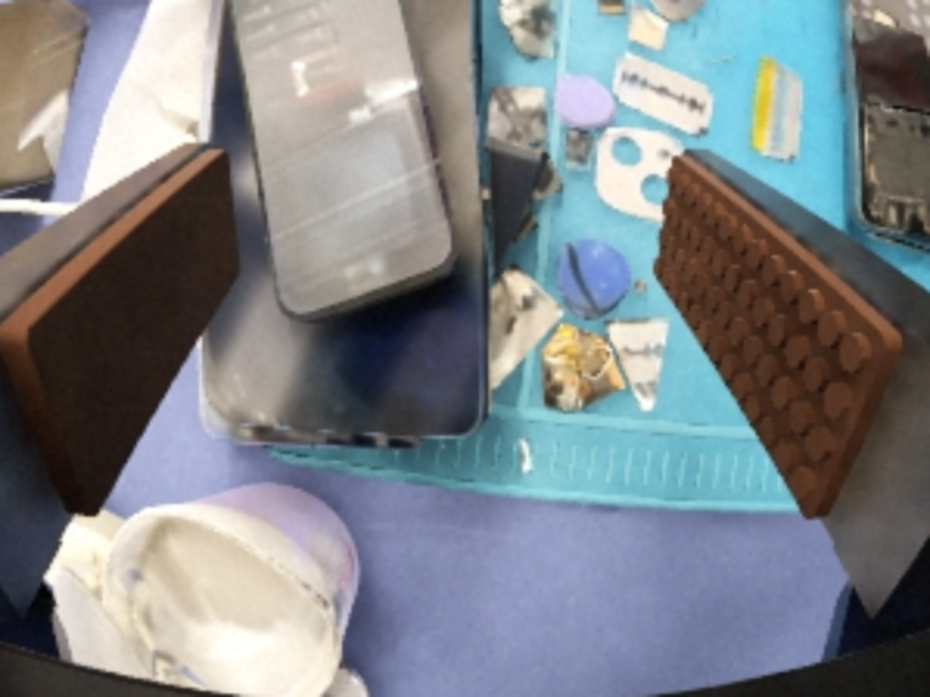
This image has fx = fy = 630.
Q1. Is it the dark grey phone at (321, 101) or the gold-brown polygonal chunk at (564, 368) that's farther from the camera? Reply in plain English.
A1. In terms of distance to the camera, between the dark grey phone at (321, 101) and the gold-brown polygonal chunk at (564, 368) the larger belongs to the gold-brown polygonal chunk.

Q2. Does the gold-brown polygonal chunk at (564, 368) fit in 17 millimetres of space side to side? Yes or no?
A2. no

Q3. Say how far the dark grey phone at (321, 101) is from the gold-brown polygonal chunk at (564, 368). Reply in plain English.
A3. Taking depth into account, the dark grey phone at (321, 101) and the gold-brown polygonal chunk at (564, 368) are 122 millimetres apart.

